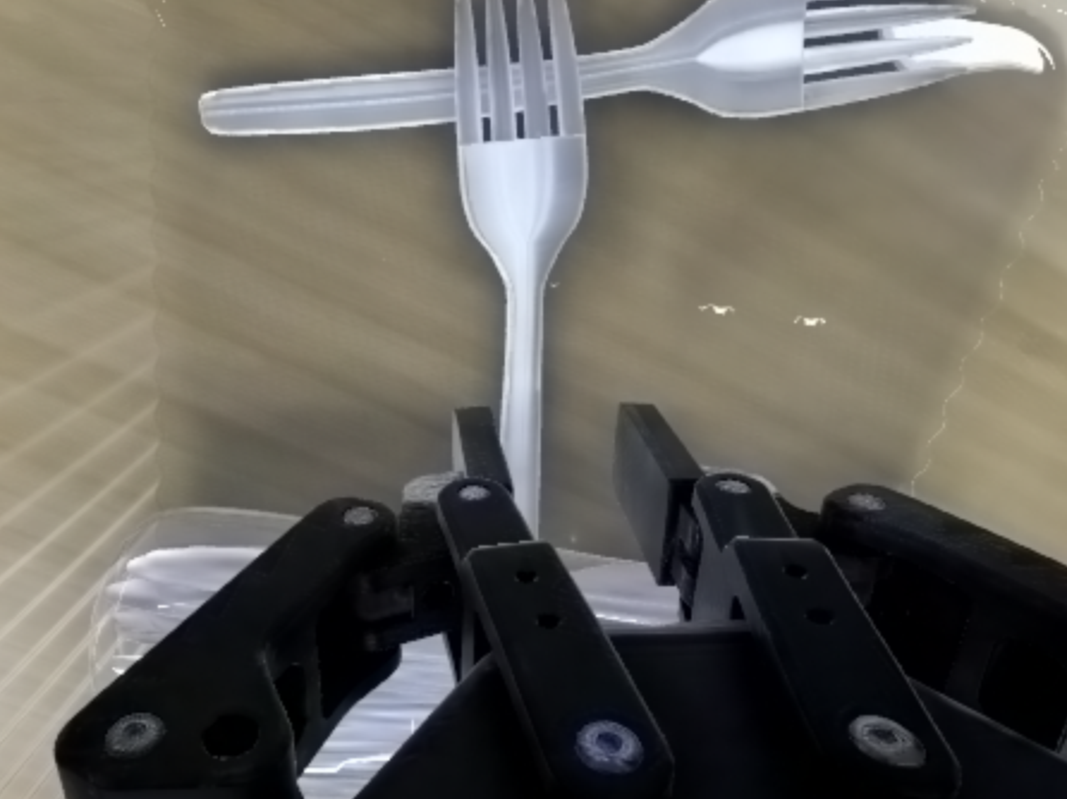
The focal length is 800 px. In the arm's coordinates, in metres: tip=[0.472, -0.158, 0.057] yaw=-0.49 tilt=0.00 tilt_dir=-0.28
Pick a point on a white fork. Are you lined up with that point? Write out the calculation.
White fork: at (510, 214)
Where the gripper would land: (536, 411)
Error right in the image ≈ -0.007 m
Error up in the image ≈ 0.046 m
Image right, in the arm's axes = (cos(yaw), sin(yaw)) = (cos(-0.49), sin(-0.49)) = (0.882, -0.471)
Image up, in the arm's axes = (-sin(yaw), cos(yaw)) = (0.471, 0.882)
Move = error right * image right + error up * image up = -0.007 * (0.882, -0.471) + 0.046 * (0.471, 0.882) = (0.015, 0.044) m
New position = tip + move = (0.472, -0.158) + (0.015, 0.044) = (0.487, -0.114) m
Length of the move = sqrt(0.015^2 + 0.044^2) = 0.046 m
Lined up (within 0.02 m)? 0.046 >= 0.02, so no
